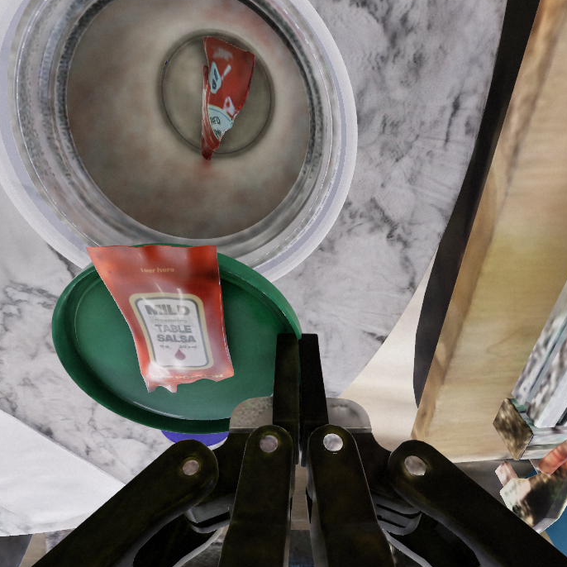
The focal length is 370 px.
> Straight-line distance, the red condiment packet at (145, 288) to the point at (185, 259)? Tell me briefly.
Looks like 1.6 centimeters.
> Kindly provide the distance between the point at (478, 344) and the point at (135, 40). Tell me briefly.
Around 29.8 centimeters, point to point.
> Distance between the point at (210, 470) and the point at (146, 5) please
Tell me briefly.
About 14.8 centimeters.
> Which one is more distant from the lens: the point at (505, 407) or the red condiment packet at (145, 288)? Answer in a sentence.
The point at (505, 407) is farther.
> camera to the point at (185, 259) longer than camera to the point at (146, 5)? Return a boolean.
false
